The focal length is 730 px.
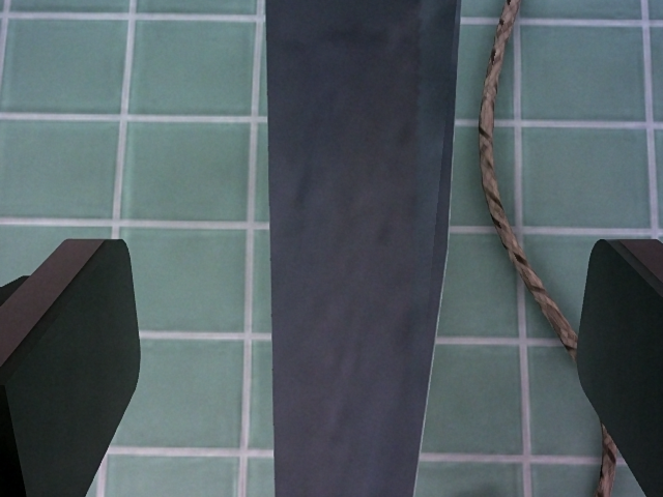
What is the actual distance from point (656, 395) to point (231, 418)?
18.4 centimetres

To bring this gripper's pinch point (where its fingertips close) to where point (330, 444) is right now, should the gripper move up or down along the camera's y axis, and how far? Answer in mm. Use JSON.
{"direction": "down", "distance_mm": 20}

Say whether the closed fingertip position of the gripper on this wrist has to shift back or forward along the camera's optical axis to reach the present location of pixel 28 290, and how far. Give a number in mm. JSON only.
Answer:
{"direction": "back", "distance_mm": 20}

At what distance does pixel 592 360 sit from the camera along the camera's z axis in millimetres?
96

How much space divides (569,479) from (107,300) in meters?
0.20

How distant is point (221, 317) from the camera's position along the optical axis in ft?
0.82

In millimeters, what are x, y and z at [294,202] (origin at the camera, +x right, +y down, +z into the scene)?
(-6, -7, 111)

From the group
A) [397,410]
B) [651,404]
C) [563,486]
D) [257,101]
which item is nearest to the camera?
[651,404]

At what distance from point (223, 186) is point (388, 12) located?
15.1 cm

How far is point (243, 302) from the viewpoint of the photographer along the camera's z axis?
250mm

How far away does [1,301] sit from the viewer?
8.4 centimetres

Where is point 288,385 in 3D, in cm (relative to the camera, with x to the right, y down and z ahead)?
(-0.6, 2.0, 10.8)

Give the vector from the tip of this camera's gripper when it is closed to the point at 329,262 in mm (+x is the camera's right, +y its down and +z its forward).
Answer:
(-4, -6, 11)

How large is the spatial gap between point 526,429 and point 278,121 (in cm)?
17.0

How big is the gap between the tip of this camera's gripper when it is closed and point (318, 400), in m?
0.02

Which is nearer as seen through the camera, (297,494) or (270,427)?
(297,494)

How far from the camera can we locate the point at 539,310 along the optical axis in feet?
0.82

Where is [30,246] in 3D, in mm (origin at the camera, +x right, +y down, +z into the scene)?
(-104, -1, 252)

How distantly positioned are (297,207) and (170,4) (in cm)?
18.4

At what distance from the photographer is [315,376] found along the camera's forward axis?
0.352 feet

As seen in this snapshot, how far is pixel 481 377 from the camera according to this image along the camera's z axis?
246mm

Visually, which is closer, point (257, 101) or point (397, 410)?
point (397, 410)

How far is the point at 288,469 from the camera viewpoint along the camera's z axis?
0.349ft

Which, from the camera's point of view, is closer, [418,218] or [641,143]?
[418,218]

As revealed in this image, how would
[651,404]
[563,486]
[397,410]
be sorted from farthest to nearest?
[563,486], [397,410], [651,404]

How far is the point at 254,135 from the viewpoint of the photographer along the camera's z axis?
258mm

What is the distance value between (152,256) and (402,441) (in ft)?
0.54
